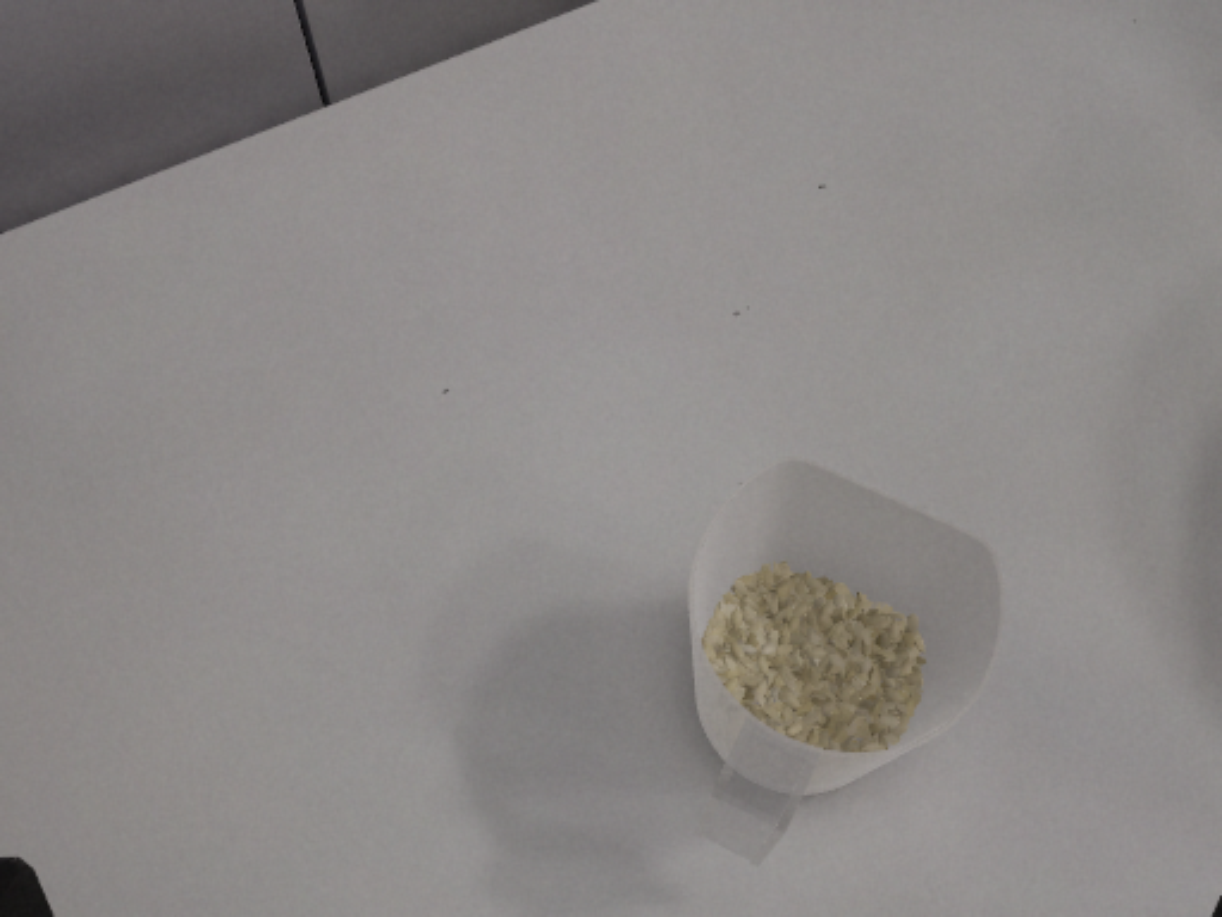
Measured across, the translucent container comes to 0.07 m.
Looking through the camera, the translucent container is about 0.32 m away.
